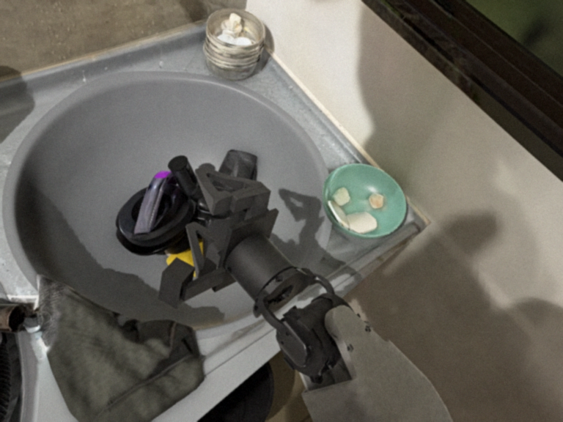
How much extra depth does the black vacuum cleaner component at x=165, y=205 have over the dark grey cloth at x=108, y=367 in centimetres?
about 30.2 cm

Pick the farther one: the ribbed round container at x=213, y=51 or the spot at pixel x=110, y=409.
the ribbed round container at x=213, y=51

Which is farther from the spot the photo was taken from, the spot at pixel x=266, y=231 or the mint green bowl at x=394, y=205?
the mint green bowl at x=394, y=205

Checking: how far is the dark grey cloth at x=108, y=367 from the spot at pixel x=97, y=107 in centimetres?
about 47.7 cm

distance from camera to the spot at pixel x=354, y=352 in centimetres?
about 40.9 cm

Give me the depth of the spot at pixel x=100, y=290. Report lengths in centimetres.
about 75.9 cm

